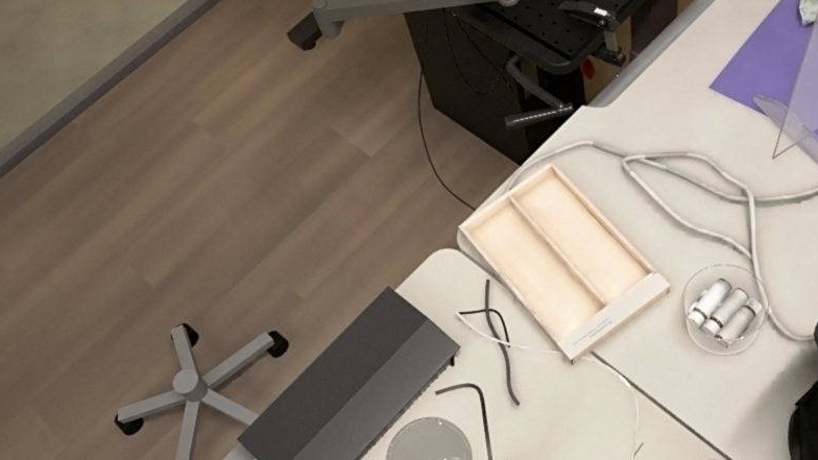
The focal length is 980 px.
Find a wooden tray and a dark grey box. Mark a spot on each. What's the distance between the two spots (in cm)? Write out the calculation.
Wooden tray: pixel (567, 297), depth ≈ 144.8 cm
Dark grey box: pixel (334, 404), depth ≈ 136.6 cm
Difference in the image plane ≈ 36.1 cm
Depth difference = 144.8 - 136.6 = 8.2 cm
Straight-line distance = √(difference in the image plane² + depth difference²) = √(36.1² + 8.2²) = 37.0 cm
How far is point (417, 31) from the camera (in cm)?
228.2
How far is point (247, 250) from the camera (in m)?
2.444
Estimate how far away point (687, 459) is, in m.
1.310
